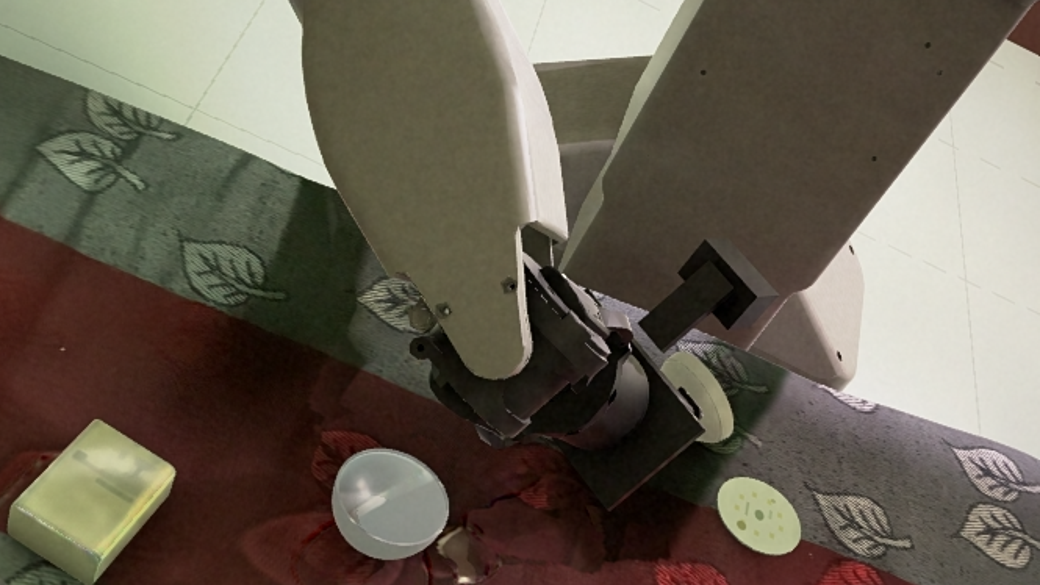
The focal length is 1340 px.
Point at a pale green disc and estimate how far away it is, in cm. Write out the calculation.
Position in the image: (774, 520)
Opposite edges: (725, 483), (792, 550)
Apparent size = sqrt((792 - 725)^2 + (550 - 483)^2) = 95 px
Real size ≈ 5.6 cm
Distance = focal length * real size / apparent size = 1340 * 5.6 / 95 = 79.0 cm
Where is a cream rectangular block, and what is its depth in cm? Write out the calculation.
Position in the image: (82, 495)
Opposite edges: (42, 556), (138, 444)
Apparent size = sqrt((138 - 42)^2 + (556 - 444)^2) = 148 px
Real size ≈ 7.0 cm
Distance = focal length * real size / apparent size = 1340 * 7.0 / 148 = 63.4 cm
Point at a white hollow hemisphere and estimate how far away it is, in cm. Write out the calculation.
Position in the image: (385, 516)
Opposite edges: (345, 461), (428, 544)
Apparent size = sqrt((428 - 345)^2 + (544 - 461)^2) = 117 px
Real size ≈ 6.0 cm
Distance = focal length * real size / apparent size = 1340 * 6.0 / 117 = 68.7 cm
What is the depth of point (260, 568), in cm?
66.0
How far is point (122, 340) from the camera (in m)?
0.720
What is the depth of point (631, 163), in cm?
100.8
